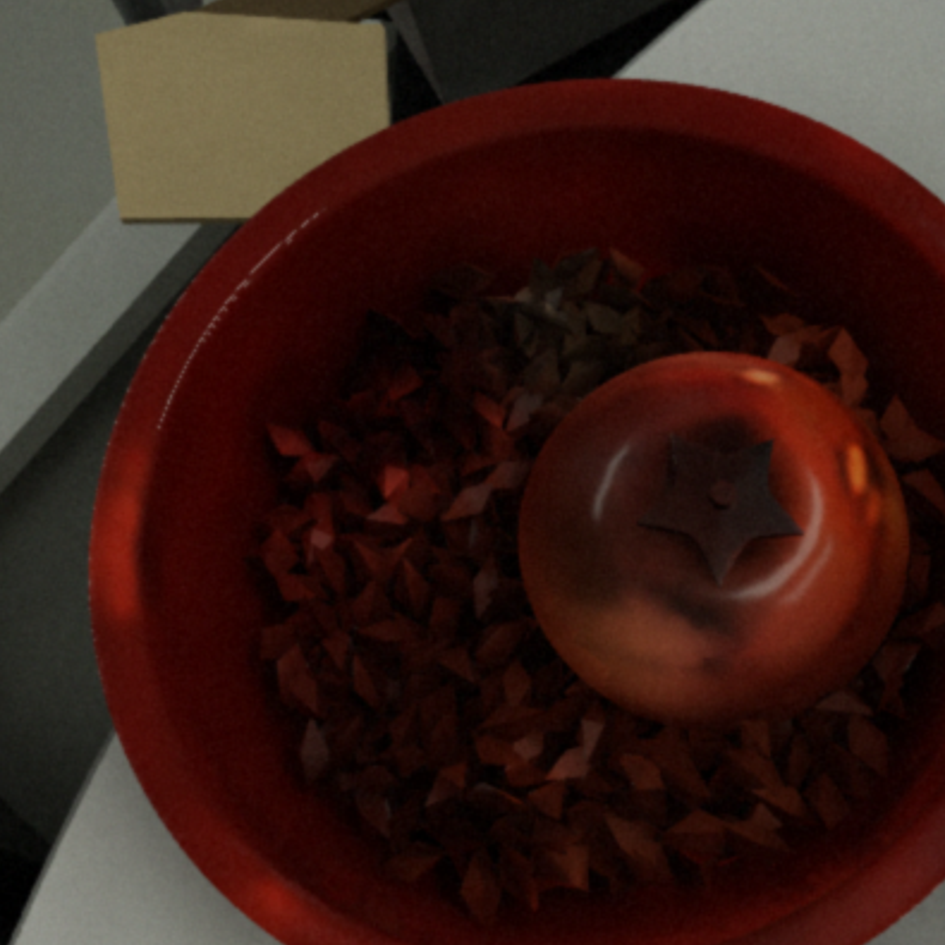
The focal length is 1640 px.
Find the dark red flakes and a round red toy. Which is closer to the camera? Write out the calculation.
Dark red flakes: pixel (422, 694), depth ≈ 28.6 cm
Round red toy: pixel (790, 515), depth ≈ 25.5 cm
Comparison: 25.5 < 28.6
Answer: round red toy
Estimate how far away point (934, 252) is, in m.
0.271
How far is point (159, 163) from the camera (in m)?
0.445
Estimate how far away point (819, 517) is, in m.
0.255
